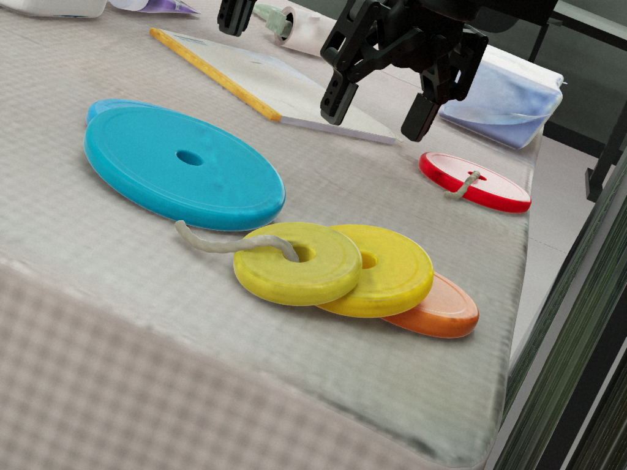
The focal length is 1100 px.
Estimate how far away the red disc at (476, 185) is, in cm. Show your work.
Real size ≈ 9.5 cm
Edges: (418, 166), (530, 204)
Size in pixels = √((530 - 418)² + (204 - 166)²) = 118 px
Distance = focal length · real size / size in pixels = 1100 · 9.5 / 118 = 88.6 cm
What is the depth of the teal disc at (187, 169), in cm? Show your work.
Real size ≈ 11.6 cm
Edges: (85, 131), (283, 206)
Size in pixels = √((283 - 85)² + (206 - 131)²) = 212 px
Distance = focal length · real size / size in pixels = 1100 · 11.6 / 212 = 60.2 cm
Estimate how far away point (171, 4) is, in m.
1.127
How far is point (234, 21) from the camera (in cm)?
107.2
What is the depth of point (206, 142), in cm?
65.0
